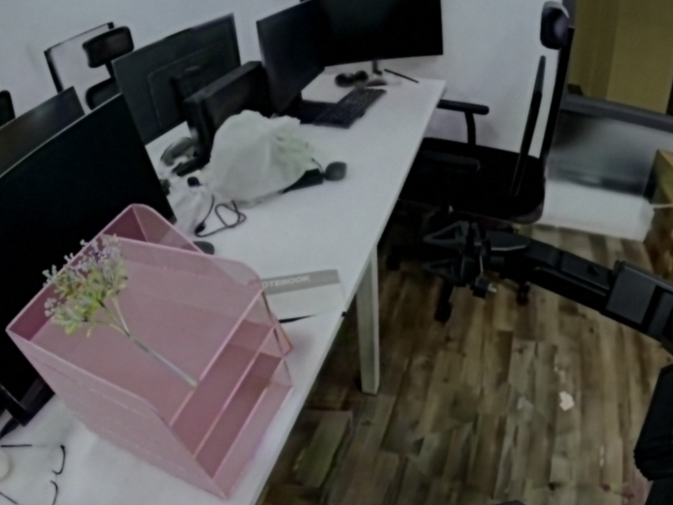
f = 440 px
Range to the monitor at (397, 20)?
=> 70.3 in.
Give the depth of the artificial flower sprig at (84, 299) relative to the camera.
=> 20.5 in.
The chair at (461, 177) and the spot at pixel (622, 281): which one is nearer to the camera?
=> The spot at pixel (622, 281).
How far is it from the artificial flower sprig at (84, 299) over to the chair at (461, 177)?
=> 57.9 in.
